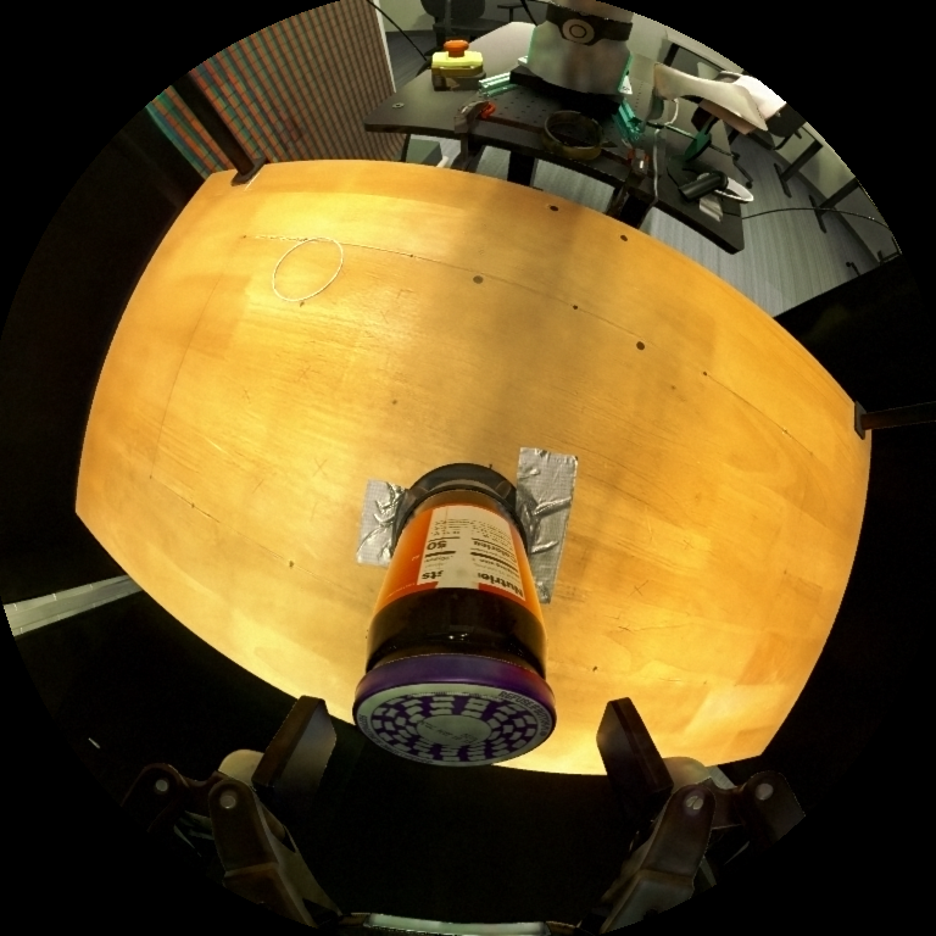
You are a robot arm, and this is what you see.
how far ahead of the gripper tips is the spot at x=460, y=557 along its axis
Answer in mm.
Around 37 mm to go.
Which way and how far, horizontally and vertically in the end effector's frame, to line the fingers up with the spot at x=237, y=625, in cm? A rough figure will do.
Go 23 cm left and 11 cm down.
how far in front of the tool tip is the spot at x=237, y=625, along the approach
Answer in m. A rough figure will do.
0.15 m more.
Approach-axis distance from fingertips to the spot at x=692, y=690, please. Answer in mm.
Close to 139 mm.
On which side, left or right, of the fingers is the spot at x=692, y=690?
Right!
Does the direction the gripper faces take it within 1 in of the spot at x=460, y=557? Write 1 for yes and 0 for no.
0
